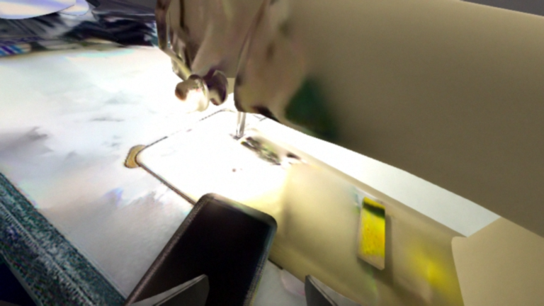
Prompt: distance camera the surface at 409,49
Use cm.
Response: Close to 9.3cm.

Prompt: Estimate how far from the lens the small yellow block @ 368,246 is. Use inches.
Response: Around 8.0in.

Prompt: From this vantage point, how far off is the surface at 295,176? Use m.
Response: I'd say 0.269m.

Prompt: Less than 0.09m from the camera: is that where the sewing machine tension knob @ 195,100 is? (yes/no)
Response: no

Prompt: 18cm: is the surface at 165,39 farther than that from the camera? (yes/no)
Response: no

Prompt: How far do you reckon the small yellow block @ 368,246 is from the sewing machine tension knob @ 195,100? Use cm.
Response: Straight line: 22.5cm.

